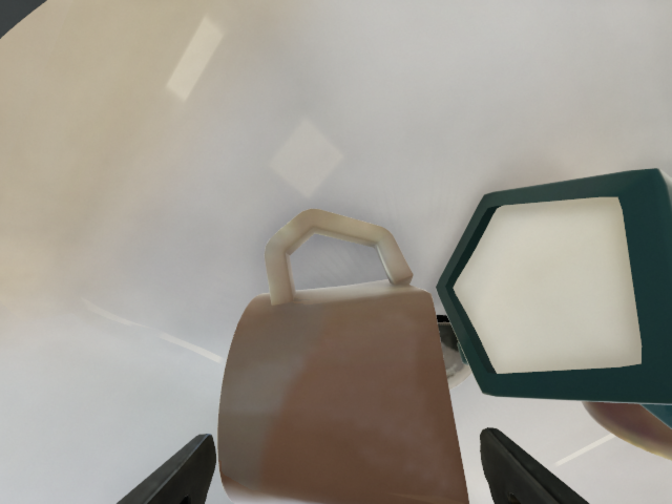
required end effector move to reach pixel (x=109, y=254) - left 112 millimeters / up 56 millimeters / forward 43 millimeters
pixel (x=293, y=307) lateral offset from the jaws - left 20 millimeters
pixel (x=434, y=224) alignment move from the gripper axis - right 50 millimeters / up 68 millimeters
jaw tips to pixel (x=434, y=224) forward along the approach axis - 67 millimeters
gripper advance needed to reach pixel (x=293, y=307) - 17 millimeters
